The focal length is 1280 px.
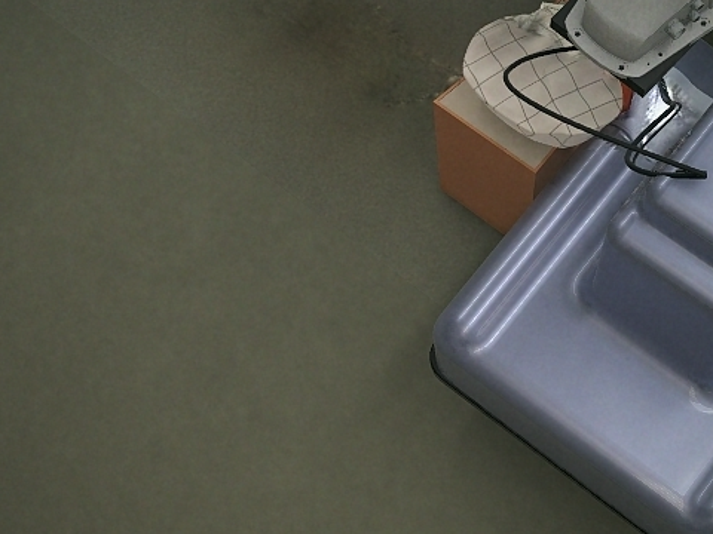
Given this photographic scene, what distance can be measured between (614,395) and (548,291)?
0.648 feet

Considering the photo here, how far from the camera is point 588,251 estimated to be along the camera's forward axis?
207.7cm

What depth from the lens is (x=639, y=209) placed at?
1762mm

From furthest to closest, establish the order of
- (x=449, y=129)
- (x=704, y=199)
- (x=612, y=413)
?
(x=449, y=129)
(x=612, y=413)
(x=704, y=199)

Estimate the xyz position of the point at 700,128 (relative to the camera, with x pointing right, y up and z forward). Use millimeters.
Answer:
(465, 188, 1723)

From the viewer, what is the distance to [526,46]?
81.48 inches

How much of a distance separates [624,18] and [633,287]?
1.284ft

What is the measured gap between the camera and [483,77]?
2075 millimetres

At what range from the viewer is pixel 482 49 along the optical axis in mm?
2102

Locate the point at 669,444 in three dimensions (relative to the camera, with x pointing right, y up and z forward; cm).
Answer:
(48.2, -27.3, 196.2)

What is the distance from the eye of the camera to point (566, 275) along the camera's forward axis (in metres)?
2.068

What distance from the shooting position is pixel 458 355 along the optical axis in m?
2.059

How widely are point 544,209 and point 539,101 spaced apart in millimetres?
179

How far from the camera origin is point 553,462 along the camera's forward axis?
2.170 m

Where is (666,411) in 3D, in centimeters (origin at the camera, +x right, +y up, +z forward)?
(48.1, -22.5, 197.9)

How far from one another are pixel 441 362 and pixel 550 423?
23.2 cm

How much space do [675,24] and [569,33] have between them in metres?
0.148

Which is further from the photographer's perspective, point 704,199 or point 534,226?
point 534,226

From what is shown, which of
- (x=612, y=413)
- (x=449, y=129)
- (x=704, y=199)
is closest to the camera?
(x=704, y=199)

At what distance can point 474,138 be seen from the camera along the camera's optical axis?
2.187 m

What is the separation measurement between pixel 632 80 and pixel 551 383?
51.3 cm

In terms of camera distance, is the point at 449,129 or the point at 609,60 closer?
the point at 609,60
